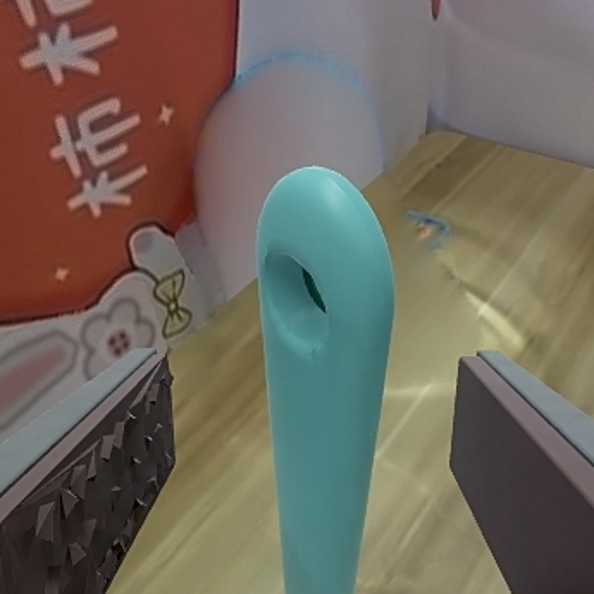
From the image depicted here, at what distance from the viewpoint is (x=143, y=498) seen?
78 mm

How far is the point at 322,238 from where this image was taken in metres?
0.065

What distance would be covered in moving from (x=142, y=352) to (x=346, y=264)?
43 mm

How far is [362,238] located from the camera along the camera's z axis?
6.4 centimetres

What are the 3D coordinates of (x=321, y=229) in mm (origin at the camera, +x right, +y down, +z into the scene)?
(3, -6, 65)

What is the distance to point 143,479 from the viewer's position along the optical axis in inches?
3.13

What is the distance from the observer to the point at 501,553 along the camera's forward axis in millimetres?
66

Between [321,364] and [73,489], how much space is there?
1.27 inches

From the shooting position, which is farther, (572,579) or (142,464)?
(142,464)

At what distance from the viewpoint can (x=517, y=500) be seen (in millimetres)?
63

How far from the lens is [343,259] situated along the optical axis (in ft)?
0.210

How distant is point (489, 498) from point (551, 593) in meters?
0.021

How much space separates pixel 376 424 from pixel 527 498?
0.024 m

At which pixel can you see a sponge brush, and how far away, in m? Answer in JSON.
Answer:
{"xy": [331, 284], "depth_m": 0.066}

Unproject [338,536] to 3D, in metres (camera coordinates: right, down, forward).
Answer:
(0.007, 0.041, 0.096)

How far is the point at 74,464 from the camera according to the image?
5.7 cm
